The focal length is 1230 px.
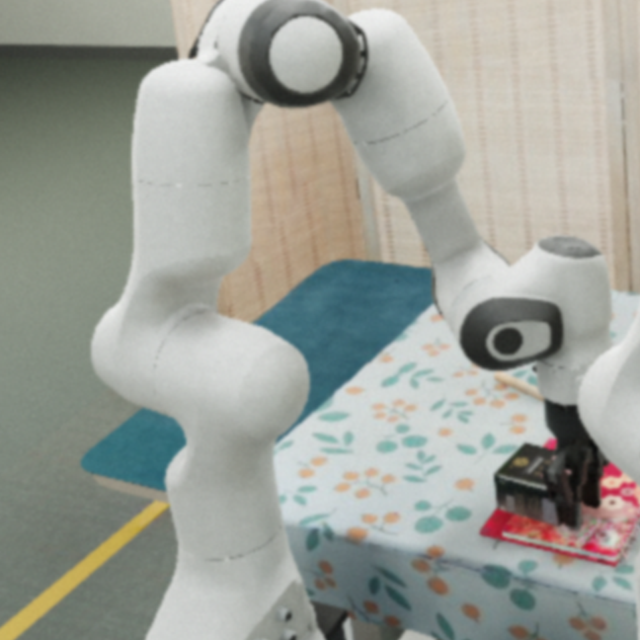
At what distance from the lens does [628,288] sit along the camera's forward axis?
215.8cm

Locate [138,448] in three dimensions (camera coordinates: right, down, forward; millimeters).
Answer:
(-252, 179, 1786)

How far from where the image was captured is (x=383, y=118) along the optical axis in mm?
1179

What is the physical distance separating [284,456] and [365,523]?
0.675ft

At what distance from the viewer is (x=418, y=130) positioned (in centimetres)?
118.5

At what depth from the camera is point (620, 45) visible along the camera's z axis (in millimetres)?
1961

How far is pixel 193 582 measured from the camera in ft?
4.27

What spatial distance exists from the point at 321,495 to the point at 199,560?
13.49 inches

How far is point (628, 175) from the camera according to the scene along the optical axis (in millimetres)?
2059

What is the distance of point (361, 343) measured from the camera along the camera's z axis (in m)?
1.97

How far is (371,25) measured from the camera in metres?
1.16

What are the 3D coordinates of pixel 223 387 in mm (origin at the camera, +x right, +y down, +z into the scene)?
(-87, 61, 1148)

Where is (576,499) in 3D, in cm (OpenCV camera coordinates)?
(29.4, 20.5, 140.6)

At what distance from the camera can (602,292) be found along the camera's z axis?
130.2 centimetres
